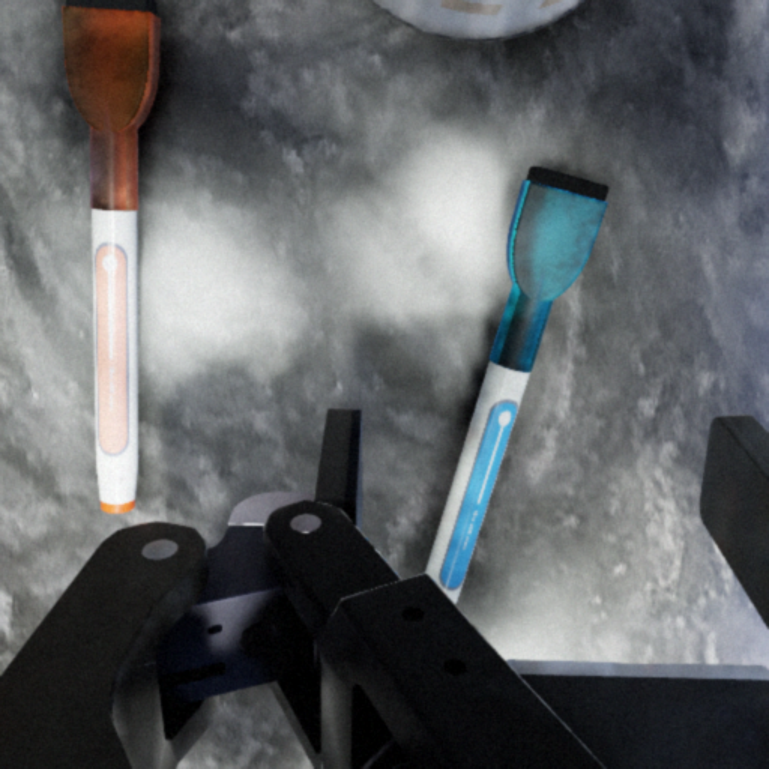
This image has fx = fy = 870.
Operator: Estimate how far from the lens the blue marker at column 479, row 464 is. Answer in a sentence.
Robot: The depth of the blue marker at column 479, row 464 is 0.209m.
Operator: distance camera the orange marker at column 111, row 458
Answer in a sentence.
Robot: The orange marker at column 111, row 458 has a depth from the camera of 0.209m.
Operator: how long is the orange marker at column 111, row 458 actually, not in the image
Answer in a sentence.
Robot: The object referred to as the orange marker at column 111, row 458 is roughly 0.090m long.
